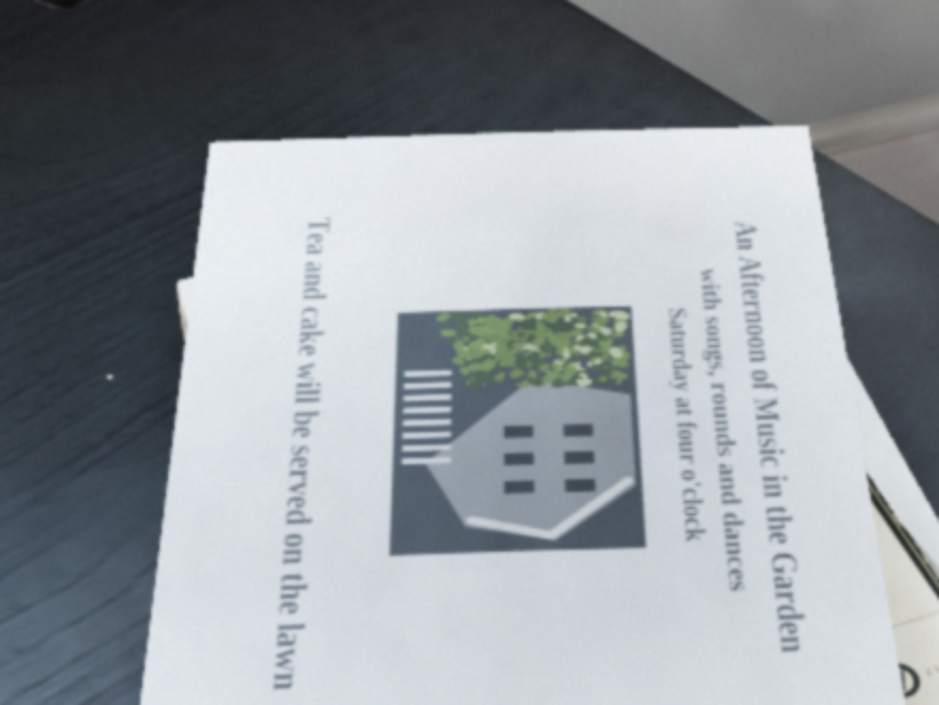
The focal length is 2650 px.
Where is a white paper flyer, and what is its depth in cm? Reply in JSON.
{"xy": [501, 546], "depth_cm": 47.4}
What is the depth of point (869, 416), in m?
0.549
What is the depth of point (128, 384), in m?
0.574
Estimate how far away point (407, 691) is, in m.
0.449
